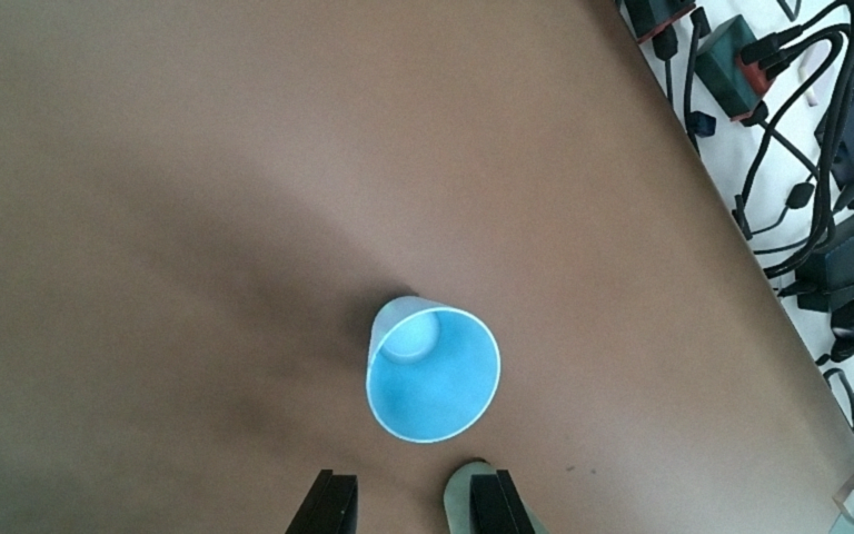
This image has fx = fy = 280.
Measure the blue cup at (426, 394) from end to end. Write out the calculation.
Actual size ≈ 7.8 cm
Edge pixels: (417, 442), (445, 305)
Size in pixels = sqrt((445 - 417)^2 + (442 - 305)^2) = 140 px
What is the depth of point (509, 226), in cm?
25.4
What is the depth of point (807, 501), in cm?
45.4
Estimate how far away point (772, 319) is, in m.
0.37
